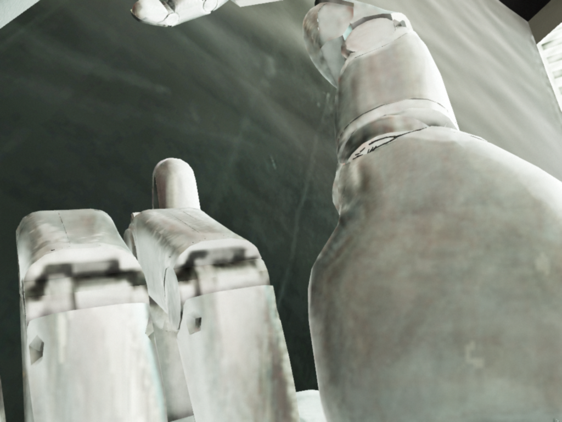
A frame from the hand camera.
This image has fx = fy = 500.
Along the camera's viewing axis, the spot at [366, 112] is 9.0 cm out.
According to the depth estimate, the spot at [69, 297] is 6.2 cm from the camera.
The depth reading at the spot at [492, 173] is 6.3 cm.
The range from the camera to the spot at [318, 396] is 10.4 cm.
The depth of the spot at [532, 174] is 6.2 cm.
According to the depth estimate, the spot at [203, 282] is 7.4 cm from the camera.
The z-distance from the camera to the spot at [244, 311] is 7.1 cm.
